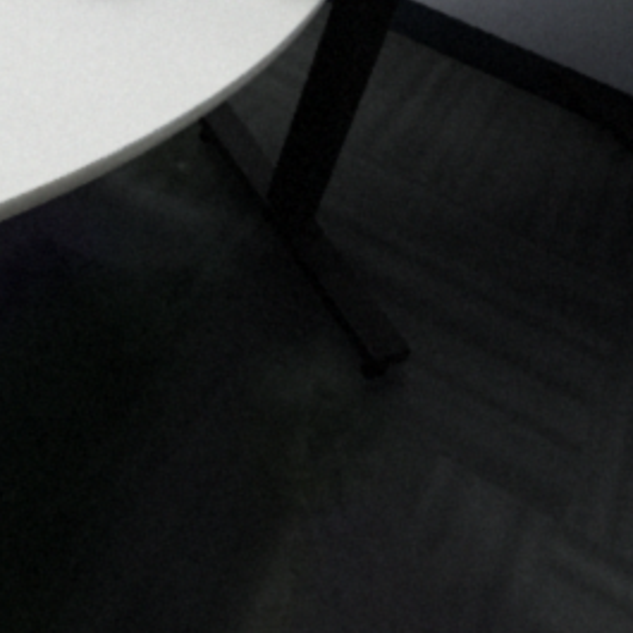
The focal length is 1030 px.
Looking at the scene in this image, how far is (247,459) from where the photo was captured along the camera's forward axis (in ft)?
4.69

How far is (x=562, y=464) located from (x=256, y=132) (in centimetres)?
81.5

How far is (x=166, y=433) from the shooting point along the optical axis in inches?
55.70

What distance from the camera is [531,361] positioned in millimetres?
1740

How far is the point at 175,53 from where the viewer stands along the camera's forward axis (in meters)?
0.75

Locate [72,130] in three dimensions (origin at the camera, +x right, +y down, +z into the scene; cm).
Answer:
(-15.9, -12.1, 65.0)

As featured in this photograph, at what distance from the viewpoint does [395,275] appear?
5.870 feet

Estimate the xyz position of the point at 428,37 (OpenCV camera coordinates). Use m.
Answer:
(0.261, -0.650, 2.387)

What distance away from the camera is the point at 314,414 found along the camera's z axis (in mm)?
1521

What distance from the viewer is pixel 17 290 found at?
1506mm

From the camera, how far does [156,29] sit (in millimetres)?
766

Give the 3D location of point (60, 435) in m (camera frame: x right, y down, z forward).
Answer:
(-0.339, 0.158, 1.357)

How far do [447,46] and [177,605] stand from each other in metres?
1.56

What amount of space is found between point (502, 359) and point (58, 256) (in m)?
0.73

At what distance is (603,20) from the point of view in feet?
7.29
